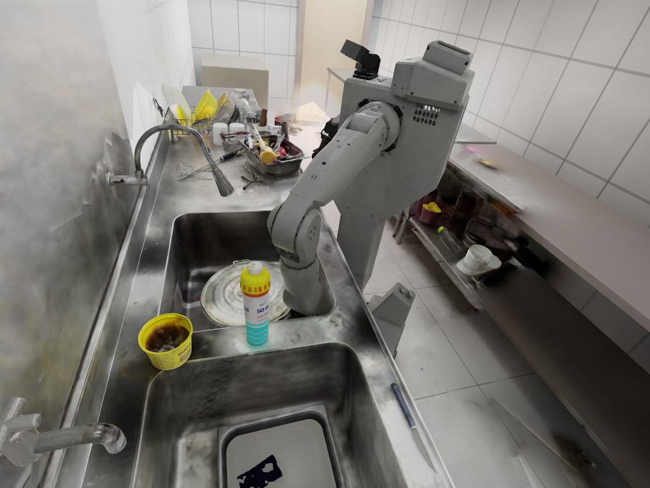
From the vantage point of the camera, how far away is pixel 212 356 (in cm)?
87.3

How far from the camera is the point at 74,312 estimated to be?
68.8 cm

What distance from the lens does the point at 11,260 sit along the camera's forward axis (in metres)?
0.502

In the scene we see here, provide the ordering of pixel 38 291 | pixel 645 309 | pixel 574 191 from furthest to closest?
pixel 574 191 > pixel 645 309 > pixel 38 291

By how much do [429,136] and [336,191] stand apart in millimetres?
451

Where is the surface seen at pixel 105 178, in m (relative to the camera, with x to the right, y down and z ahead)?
(-0.601, -0.180, 0.915)

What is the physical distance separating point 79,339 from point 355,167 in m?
0.731

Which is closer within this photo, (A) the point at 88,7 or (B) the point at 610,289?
(A) the point at 88,7

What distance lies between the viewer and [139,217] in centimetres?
118.1

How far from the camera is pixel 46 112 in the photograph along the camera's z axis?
632 millimetres

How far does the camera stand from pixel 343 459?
0.990 metres

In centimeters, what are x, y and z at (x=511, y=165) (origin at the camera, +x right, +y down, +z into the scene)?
(127.7, -53.6, 228.7)

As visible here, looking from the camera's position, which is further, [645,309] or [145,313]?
[645,309]

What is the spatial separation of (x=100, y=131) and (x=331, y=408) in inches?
42.25

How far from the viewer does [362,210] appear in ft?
4.271

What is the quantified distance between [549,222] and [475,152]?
0.925 m

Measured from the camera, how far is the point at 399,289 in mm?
1534
